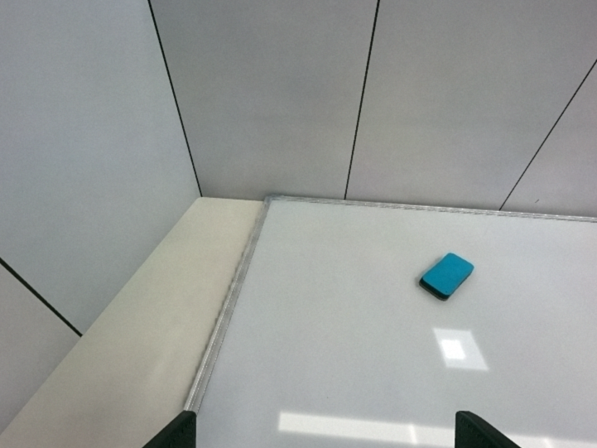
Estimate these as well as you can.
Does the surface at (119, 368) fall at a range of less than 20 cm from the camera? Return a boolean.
False

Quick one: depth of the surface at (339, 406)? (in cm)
28.7 cm

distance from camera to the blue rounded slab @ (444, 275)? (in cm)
42.4 cm

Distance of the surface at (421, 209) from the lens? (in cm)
61.2 cm

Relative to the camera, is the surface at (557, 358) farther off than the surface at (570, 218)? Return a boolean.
False

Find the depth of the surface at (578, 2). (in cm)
38.2 cm

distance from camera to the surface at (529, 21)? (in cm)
40.2 cm

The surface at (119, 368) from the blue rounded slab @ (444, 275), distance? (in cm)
51.5 cm

